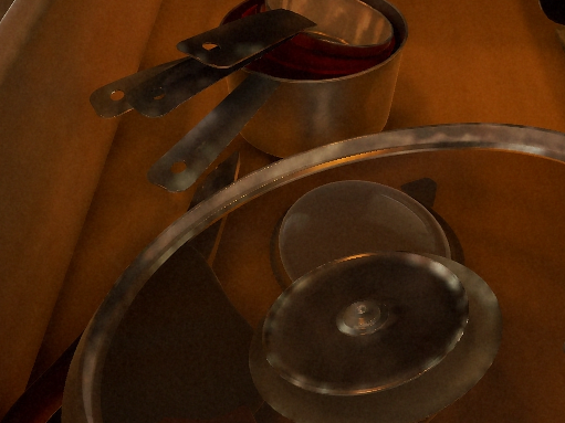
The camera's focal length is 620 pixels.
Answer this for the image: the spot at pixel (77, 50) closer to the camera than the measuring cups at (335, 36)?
yep

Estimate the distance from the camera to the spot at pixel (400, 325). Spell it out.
one hundred seventy-one millimetres

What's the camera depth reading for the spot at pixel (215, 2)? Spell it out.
three hundred seventy-seven millimetres

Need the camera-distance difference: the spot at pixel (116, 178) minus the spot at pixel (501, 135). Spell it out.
seventy millimetres

